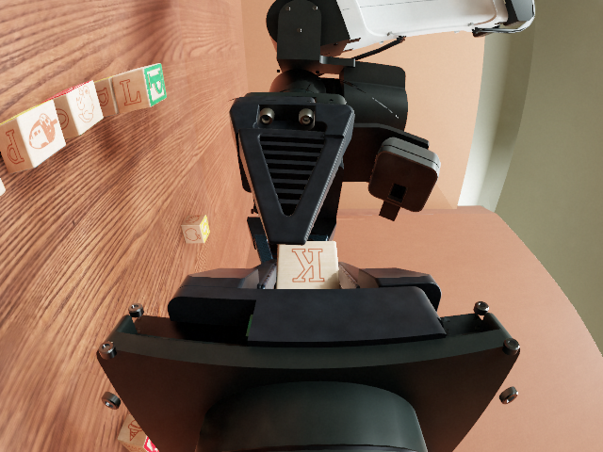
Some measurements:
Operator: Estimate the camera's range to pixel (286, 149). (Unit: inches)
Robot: Roughly 5.3 in from the viewpoint.
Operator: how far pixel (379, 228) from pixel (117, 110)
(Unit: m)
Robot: About 0.864 m, straight-line.
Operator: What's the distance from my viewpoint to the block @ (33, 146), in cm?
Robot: That's 10.1 cm.
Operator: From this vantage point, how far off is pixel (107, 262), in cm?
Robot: 21.1 cm.
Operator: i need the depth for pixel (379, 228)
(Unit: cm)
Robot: I'd estimate 93.9 cm.
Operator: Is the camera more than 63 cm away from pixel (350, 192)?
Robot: yes
